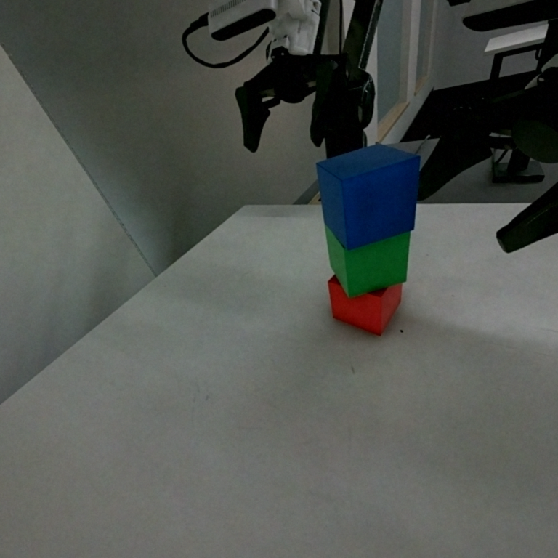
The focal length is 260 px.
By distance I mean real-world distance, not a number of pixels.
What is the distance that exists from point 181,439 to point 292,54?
1.322 ft

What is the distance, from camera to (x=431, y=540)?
0.447 feet

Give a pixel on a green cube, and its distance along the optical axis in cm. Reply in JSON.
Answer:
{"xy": [360, 267], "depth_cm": 19.9}

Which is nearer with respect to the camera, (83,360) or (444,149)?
(444,149)

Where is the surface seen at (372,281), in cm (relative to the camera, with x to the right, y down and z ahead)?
(7.5, 0.2, 20.9)

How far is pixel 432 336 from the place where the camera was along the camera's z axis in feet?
0.745

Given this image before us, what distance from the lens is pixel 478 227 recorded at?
0.329 m

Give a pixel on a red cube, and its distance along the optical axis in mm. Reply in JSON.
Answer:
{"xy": [358, 308], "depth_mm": 234}

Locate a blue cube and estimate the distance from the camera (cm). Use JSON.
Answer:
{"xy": [381, 185], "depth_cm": 16.0}

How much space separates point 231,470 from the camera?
0.183m

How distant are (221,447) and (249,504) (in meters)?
0.043

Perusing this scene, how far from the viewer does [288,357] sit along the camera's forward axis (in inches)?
9.61

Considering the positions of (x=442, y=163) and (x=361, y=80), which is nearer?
(x=442, y=163)

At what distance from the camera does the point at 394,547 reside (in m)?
0.137

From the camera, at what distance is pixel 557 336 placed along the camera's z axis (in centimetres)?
20.2

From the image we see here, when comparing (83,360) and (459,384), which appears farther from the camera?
(83,360)

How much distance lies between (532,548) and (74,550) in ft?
0.864

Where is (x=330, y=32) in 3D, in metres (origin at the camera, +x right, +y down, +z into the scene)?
(0.262, -1.262, 1.328)

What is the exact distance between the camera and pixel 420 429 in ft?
0.575

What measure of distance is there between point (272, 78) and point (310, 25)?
0.065 metres
